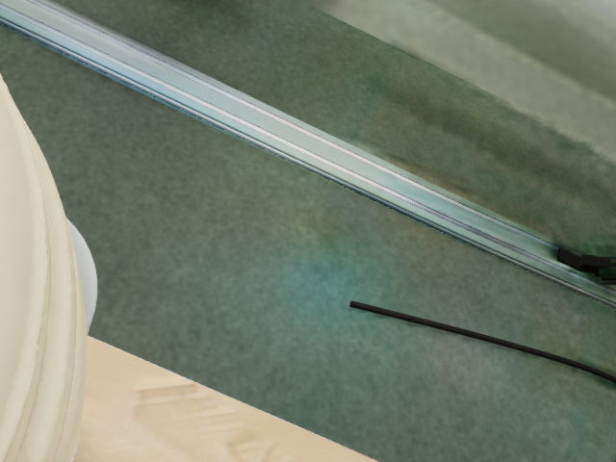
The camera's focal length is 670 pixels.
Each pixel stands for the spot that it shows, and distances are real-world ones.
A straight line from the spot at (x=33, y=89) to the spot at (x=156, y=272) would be 373 mm long.
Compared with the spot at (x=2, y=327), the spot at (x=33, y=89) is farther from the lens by 998 mm.
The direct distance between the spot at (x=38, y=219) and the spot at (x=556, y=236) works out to 1303 mm.
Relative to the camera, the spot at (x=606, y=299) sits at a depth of 1240 mm.
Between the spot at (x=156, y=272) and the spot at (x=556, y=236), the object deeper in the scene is the spot at (x=556, y=236).
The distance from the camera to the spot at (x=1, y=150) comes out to 91 mm.
